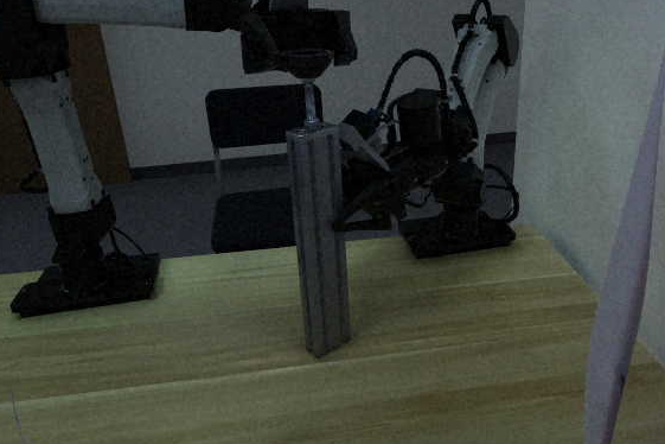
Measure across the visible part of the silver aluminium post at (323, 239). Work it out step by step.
Real size ≈ 6.2 cm
Edge pixels: (296, 242), (344, 238)
Apparent size = sqrt((344 - 296)^2 + (242 - 238)^2) = 48 px
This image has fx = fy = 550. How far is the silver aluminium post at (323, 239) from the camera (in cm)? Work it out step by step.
Distance from the camera = focal length * real size / apparent size = 550 * 6.2 / 48 = 71.0 cm
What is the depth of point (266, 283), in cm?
90.1
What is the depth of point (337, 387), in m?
0.68
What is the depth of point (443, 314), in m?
0.81
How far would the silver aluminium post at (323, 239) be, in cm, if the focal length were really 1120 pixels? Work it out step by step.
Distance from the camera = focal length * real size / apparent size = 1120 * 6.2 / 48 = 144.7 cm
